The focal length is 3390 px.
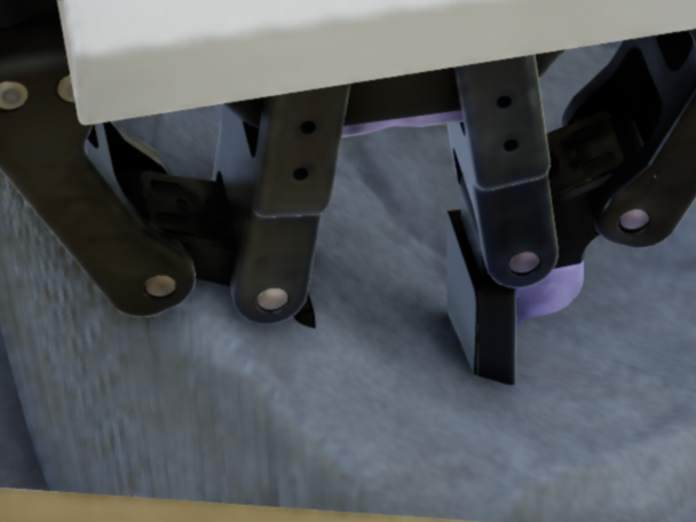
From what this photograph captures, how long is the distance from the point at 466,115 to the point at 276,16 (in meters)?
0.134

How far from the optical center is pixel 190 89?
1.287 feet

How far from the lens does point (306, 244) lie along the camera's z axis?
53.0 centimetres

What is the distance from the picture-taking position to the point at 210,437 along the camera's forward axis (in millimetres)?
556

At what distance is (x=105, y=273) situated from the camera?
20.70 inches

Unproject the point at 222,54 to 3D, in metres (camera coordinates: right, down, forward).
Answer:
(-0.014, -0.023, 0.386)

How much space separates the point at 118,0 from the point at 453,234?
0.611 ft

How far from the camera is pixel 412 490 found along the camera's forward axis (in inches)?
21.30

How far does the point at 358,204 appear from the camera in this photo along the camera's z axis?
23.38 inches

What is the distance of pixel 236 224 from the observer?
533mm

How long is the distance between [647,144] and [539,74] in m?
0.026

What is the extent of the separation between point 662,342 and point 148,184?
12.0 cm

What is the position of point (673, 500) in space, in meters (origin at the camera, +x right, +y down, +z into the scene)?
(0.054, 0.040, 0.564)

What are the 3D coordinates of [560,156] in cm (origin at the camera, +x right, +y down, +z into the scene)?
(3.4, -1.7, 54.7)

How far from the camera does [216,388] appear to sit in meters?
0.545

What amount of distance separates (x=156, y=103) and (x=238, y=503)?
17.9cm

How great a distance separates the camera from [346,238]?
1.899ft
